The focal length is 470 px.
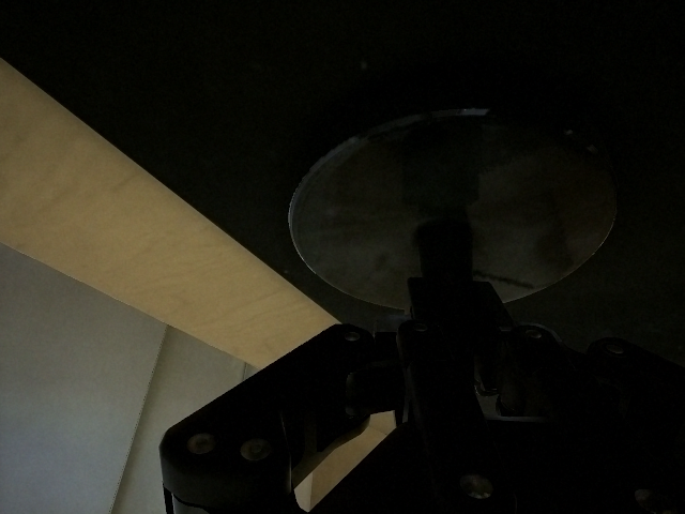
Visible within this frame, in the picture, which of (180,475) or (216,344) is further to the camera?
(216,344)

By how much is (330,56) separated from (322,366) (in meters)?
0.093

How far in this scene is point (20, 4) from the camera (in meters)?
0.137

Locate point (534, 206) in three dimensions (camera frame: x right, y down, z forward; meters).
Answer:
(0.065, -0.017, 0.161)

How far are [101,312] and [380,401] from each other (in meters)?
0.612

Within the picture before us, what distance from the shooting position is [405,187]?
15.7 centimetres

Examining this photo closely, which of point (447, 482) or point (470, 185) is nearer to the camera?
point (447, 482)

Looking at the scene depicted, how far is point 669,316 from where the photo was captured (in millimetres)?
246

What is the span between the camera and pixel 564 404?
3.53 inches

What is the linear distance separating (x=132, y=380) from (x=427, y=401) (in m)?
0.649

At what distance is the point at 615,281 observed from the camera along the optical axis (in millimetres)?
234

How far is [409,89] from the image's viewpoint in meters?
0.141

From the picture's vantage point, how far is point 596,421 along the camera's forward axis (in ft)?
0.279

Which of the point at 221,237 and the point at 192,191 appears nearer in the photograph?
the point at 192,191

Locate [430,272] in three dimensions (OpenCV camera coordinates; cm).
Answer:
(3.1, 0.5, 16.5)

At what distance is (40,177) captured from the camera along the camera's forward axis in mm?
205

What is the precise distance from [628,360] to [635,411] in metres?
0.019
